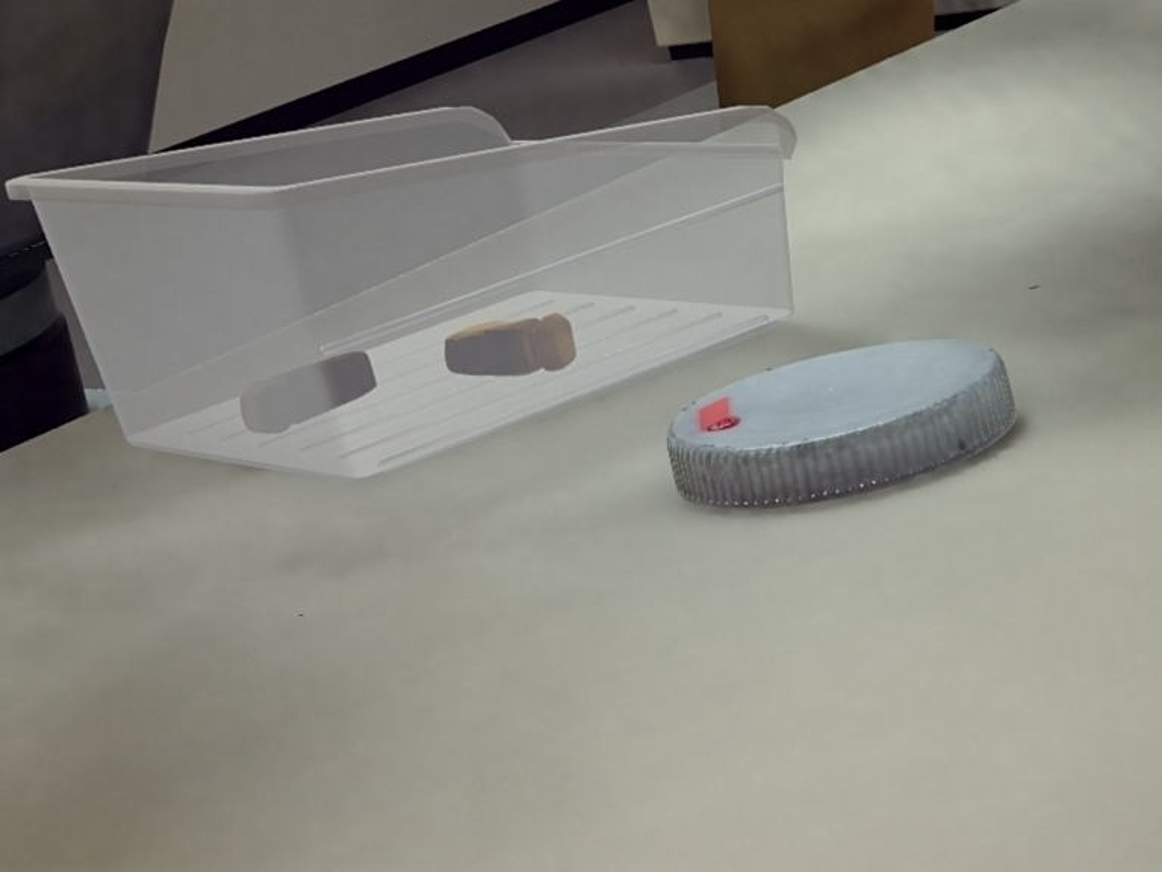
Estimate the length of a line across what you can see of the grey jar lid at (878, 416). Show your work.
Actual span ≈ 5.0 cm
Edges: (670, 463), (1010, 387)
Apparent span = sqrt((1010 - 670)^2 + (463 - 387)^2) = 348 px
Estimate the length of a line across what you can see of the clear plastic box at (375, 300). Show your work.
Actual span ≈ 12.2 cm
Edges: (91, 347), (788, 233)
Apparent span = sqrt((788 - 91)^2 + (347 - 233)^2) = 706 px
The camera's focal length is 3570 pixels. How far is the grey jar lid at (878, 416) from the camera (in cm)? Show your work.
Depth = focal length * actual span / apparent span = 3570 * 5.0 / 348 = 51.3 cm
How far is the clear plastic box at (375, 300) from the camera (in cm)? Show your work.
Depth = focal length * actual span / apparent span = 3570 * 12.2 / 706 = 61.7 cm
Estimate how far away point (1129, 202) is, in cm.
64.3
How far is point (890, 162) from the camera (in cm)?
73.3
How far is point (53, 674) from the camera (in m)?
0.50
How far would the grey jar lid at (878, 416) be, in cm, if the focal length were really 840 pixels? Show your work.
Depth = focal length * actual span / apparent span = 840 * 5.0 / 348 = 12.1 cm
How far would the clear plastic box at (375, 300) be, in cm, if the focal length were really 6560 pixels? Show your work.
Depth = focal length * actual span / apparent span = 6560 * 12.2 / 706 = 113.4 cm
